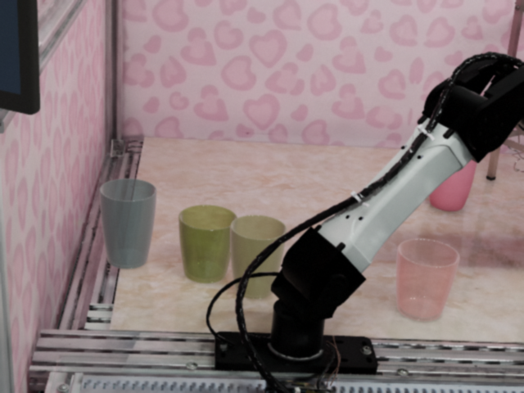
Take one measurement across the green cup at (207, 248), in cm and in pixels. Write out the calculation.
Physical size ≈ 11.4 cm
Edge pixels: (207, 204), (207, 283)
Size in pixels = 283 - 204 = 79 px
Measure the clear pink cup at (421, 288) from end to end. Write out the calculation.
Physical size ≈ 11.4 cm
Edge pixels: (415, 320), (431, 239)
Size in pixels = √((431 - 415)² + (320 - 239)²) = 83 px
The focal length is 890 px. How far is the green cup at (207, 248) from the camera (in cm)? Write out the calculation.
Depth = focal length × physical size / size in pixels = 890 × 11.4 / 79 = 128.4 cm
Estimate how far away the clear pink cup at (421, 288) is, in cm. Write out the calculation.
Depth = focal length × physical size / size in pixels = 890 × 11.4 / 83 = 122.2 cm
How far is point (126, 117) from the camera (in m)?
1.801
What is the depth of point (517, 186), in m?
1.681
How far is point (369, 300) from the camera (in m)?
1.252
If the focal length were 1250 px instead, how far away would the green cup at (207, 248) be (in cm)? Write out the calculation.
Depth = focal length × physical size / size in pixels = 1250 × 11.4 / 79 = 180.4 cm
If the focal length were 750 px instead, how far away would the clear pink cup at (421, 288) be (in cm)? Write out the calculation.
Depth = focal length × physical size / size in pixels = 750 × 11.4 / 83 = 103.0 cm
